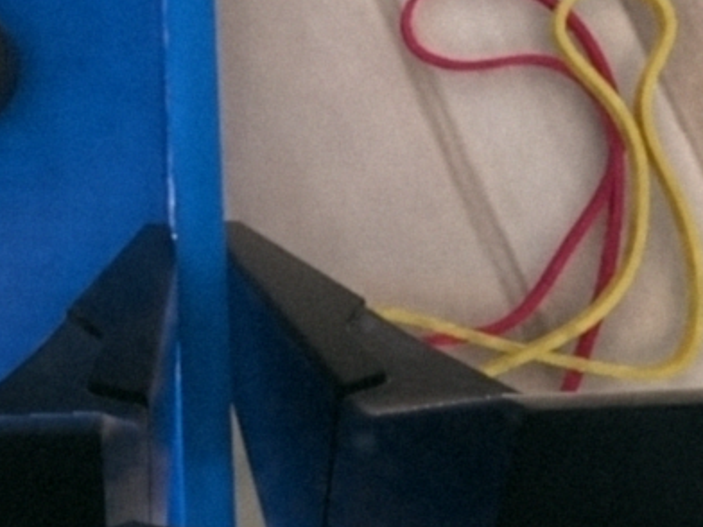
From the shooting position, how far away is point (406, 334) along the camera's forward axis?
2.97 inches

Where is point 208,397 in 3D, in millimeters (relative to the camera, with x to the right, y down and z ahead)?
(-19, 17, 93)

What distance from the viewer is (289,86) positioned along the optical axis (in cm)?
16.3

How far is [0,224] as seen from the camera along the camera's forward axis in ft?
0.46

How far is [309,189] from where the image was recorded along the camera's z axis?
6.51 inches

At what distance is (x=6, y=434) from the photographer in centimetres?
3.3

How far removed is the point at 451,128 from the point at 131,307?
0.362 feet

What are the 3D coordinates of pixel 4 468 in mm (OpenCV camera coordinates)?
(-17, 10, 34)

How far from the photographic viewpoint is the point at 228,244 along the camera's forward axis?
9.5cm

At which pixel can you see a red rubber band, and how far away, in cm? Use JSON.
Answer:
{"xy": [610, 244], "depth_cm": 16.9}

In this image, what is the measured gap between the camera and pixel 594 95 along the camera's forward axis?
0.17 meters

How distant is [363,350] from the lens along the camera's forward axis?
7.0cm

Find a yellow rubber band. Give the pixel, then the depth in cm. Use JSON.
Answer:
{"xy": [633, 140], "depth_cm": 16.3}
